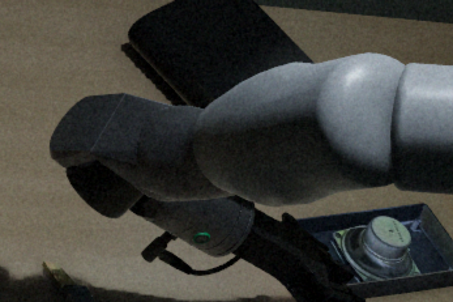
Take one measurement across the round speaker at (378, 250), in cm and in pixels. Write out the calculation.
Actual span ~ 5.6 cm
Endpoints: (346, 258), (411, 242)
Span in pixels = sqrt((411 - 346)**2 + (258 - 242)**2) = 67 px
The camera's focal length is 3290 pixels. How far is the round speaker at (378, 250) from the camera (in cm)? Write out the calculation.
Distance = focal length * actual span / span in pixels = 3290 * 5.6 / 67 = 275.0 cm
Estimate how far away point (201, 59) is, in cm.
280.2
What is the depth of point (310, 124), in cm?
213.5
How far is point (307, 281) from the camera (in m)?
2.576
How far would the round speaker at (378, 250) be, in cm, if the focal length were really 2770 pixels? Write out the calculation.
Distance = focal length * actual span / span in pixels = 2770 * 5.6 / 67 = 231.5 cm
